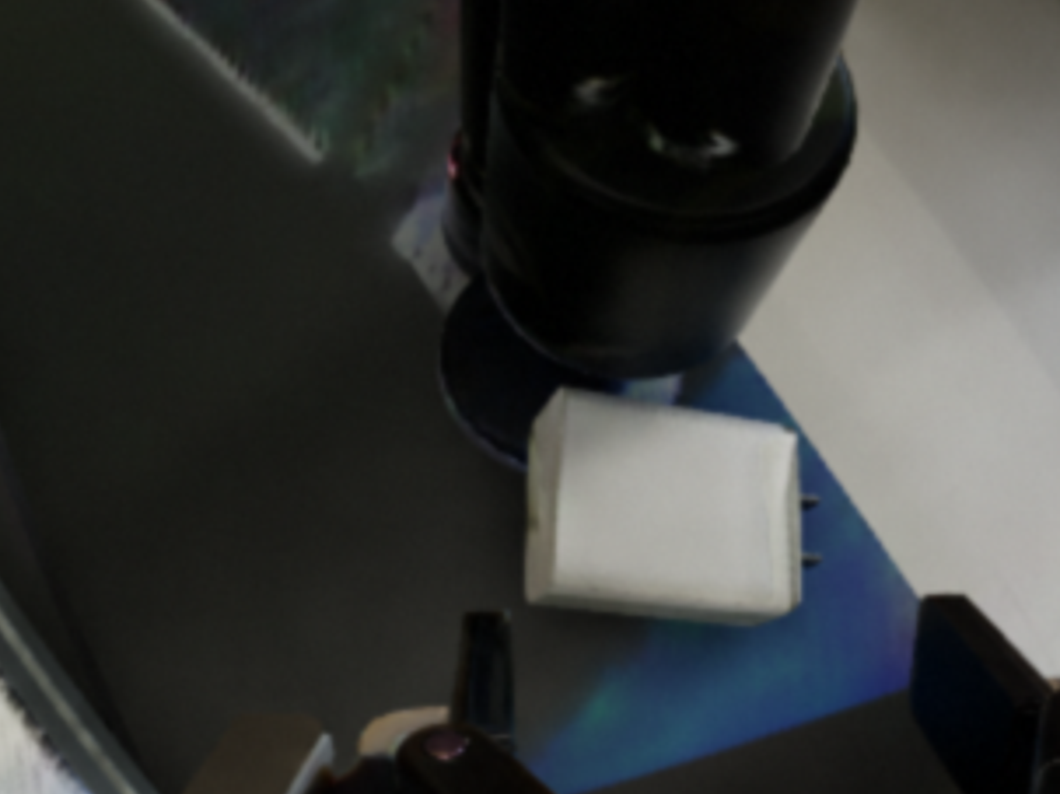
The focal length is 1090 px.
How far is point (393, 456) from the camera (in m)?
0.229
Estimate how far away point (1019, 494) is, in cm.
101.7
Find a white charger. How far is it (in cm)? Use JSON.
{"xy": [606, 494], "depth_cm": 19.2}
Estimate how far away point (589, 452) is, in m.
0.193
